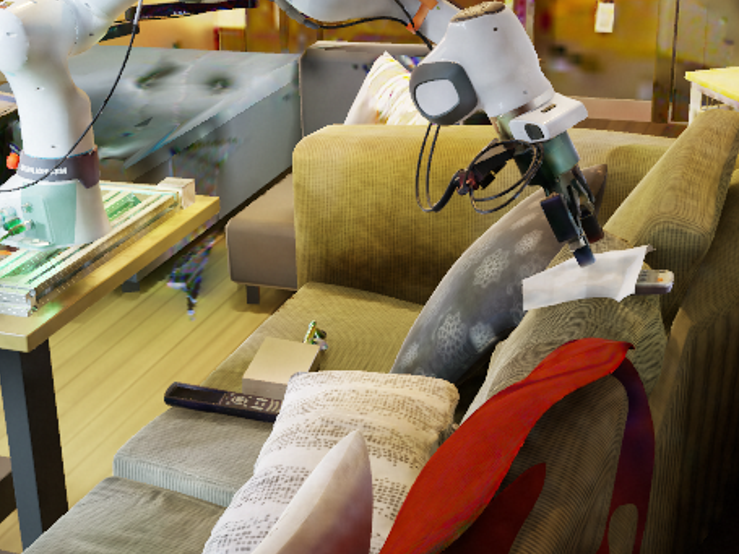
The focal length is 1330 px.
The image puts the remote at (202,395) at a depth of 223 centimetres.
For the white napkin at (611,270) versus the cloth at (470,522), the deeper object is the white napkin.
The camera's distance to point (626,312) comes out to 166 centimetres.
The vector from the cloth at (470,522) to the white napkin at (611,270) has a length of 72 centimetres.
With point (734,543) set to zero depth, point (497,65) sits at -48 centimetres.
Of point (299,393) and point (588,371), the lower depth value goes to point (588,371).
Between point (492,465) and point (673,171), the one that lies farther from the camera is point (673,171).
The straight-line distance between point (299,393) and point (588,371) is 78 centimetres.
